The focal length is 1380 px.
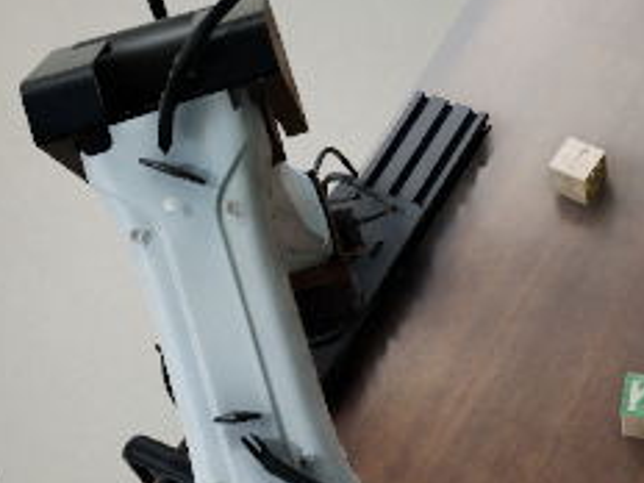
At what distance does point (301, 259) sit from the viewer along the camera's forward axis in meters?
0.79

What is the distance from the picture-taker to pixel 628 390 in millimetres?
850

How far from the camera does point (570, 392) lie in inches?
35.13

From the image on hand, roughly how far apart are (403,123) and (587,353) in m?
0.23

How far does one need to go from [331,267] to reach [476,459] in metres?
0.17

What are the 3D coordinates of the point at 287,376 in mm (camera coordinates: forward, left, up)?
(485, 12, -47)

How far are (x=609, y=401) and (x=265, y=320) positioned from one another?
1.477 feet

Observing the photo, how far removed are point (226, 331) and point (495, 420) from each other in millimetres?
440

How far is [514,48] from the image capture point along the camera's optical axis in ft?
3.51

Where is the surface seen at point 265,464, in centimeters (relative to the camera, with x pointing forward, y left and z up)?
(47.1, 1.9, -7.5)

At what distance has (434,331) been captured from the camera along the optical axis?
0.94 metres

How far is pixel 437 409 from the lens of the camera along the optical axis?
90.8 centimetres

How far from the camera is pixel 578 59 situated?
105.0 cm

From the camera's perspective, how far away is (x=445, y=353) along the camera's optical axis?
93.1 cm

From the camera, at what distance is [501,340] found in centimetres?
92.7

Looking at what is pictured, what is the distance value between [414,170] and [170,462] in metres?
0.27

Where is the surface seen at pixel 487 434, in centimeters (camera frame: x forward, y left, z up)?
(89.0, -10.7, -12.5)
